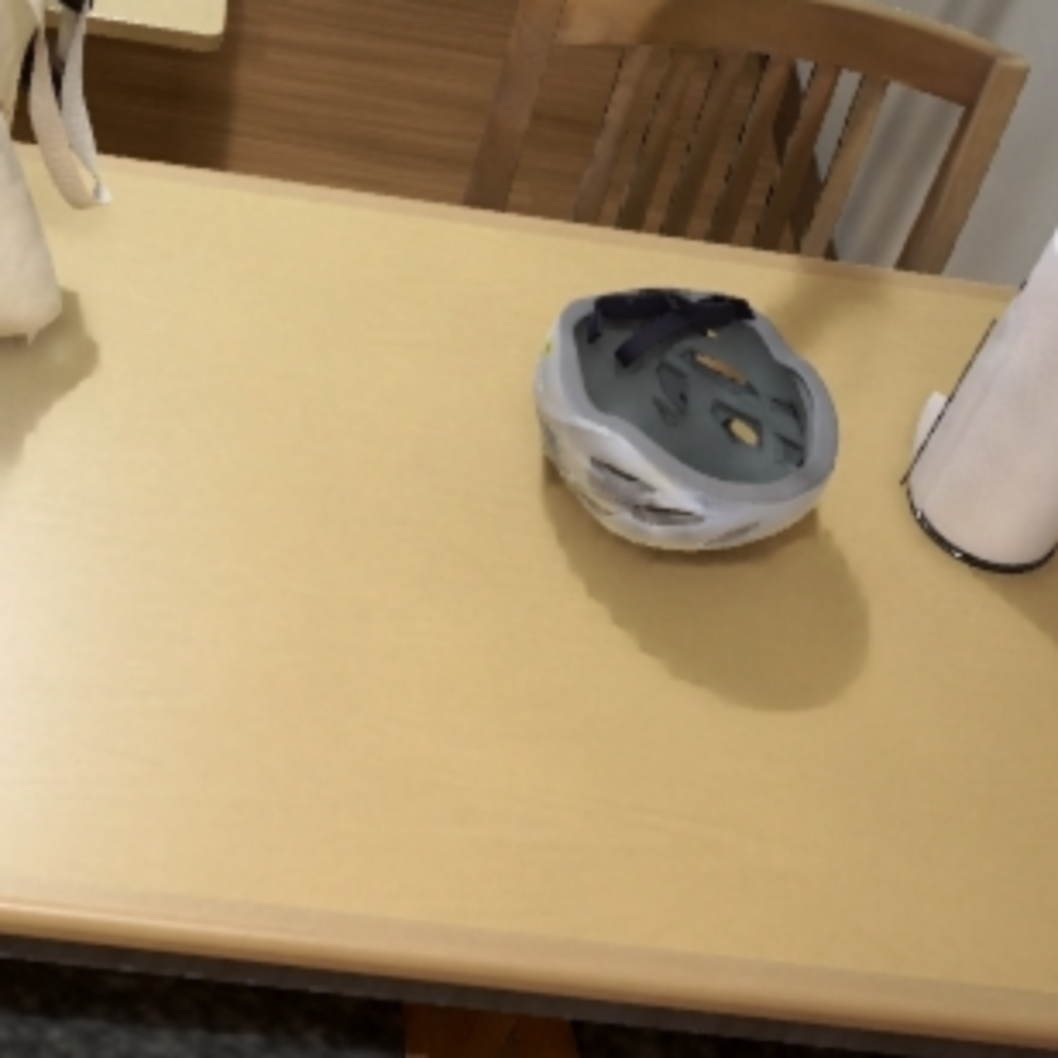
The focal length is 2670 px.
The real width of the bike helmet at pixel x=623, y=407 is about 22 centimetres.
